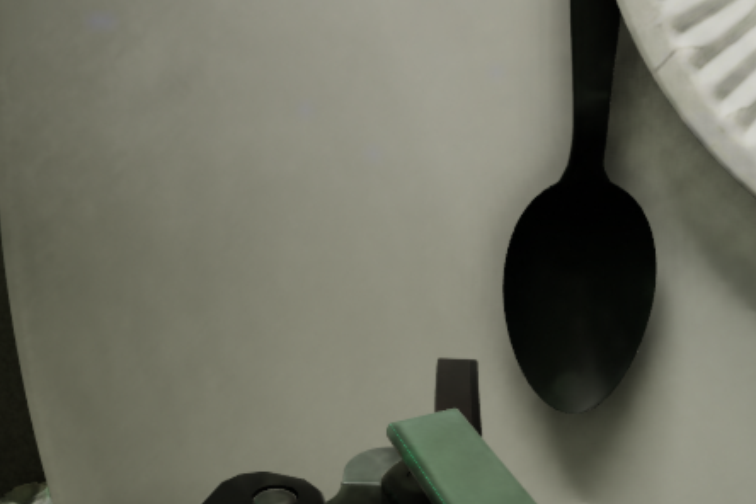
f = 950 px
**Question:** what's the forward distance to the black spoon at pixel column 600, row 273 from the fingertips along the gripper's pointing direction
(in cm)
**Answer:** 8.2

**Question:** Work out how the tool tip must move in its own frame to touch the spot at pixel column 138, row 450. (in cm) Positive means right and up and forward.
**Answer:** -11.6, -5.7, +8.4

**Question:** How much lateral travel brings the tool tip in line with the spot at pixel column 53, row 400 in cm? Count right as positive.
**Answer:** -13.9

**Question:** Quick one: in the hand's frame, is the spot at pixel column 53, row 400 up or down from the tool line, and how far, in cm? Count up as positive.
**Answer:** -4.3

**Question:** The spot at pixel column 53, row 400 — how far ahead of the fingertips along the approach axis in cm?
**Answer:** 8.5

